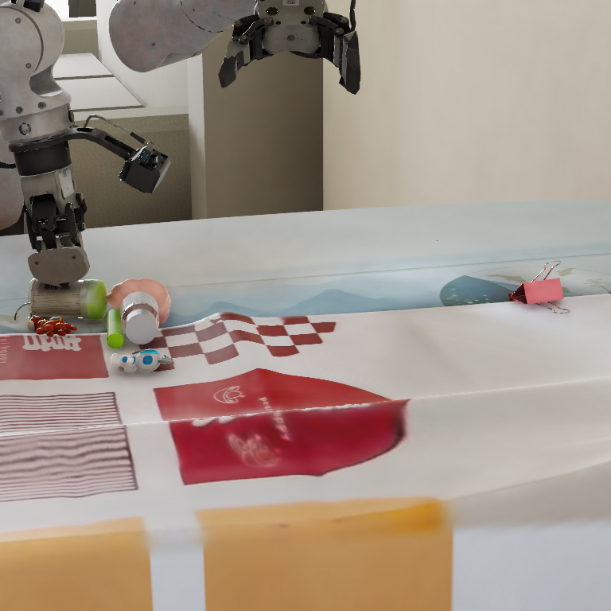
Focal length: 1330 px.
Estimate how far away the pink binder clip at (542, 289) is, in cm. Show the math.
Real span ≈ 5.6 cm
Endpoints: (509, 296), (561, 286)
Apparent span = sqrt((561 - 509)^2 + (296 - 286)^2) = 53 px
Depth = focal length * real span / apparent span = 1330 * 5.6 / 53 = 140.5 cm
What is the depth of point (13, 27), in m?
1.27
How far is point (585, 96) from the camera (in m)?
1.94
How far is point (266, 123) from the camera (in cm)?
325.4
